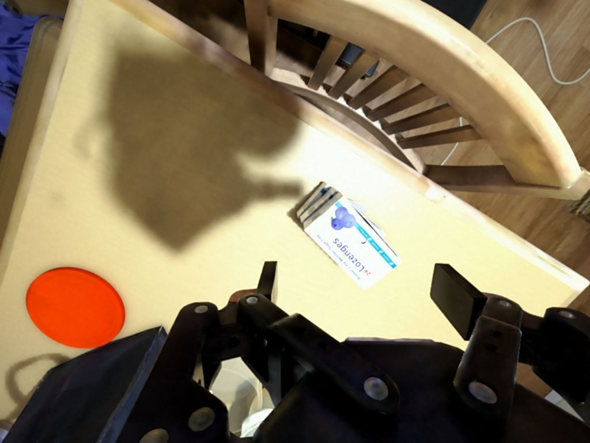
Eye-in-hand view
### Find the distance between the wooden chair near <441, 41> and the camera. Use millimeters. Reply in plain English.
The depth is 275 mm.

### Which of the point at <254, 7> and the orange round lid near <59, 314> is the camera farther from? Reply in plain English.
That would be the orange round lid near <59, 314>.

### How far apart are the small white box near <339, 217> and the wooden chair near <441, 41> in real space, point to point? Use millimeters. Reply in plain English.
Around 206 mm, point to point.

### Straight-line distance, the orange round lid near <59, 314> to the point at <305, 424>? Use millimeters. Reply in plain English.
About 590 mm, straight-line.

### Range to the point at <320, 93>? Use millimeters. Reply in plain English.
It's roughly 579 mm from the lens.

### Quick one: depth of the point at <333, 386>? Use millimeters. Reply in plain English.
Depth: 71 mm.

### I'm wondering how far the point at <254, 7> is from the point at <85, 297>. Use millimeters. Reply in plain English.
The distance is about 503 mm.

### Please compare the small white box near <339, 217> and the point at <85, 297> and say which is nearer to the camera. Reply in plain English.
The small white box near <339, 217>, I think.

